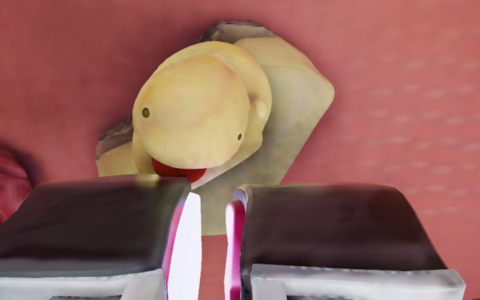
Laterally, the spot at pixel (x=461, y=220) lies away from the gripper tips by 7.9 centimeters right.
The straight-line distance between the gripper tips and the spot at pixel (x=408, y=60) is 7.0 centimeters.
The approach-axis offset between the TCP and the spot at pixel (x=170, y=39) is 4.3 centimeters.
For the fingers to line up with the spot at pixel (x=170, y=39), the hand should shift 1.4 centimeters left.
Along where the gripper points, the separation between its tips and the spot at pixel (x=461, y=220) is 4.2 centimeters.
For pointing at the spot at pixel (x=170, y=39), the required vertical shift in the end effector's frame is up.
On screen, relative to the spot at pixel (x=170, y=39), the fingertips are lower.
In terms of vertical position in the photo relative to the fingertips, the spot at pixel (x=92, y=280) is further down.
